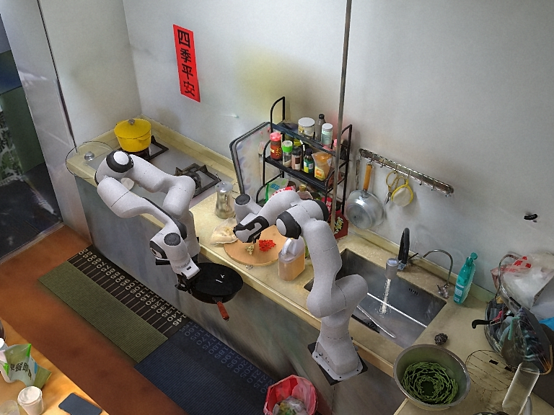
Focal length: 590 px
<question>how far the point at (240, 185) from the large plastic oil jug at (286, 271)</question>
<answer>0.54 m</answer>
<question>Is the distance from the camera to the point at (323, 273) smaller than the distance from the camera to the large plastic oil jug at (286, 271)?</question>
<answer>yes</answer>
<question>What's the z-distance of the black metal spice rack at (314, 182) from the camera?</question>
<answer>2.80 m</answer>
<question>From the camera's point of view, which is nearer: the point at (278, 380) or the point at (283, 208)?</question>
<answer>the point at (283, 208)</answer>
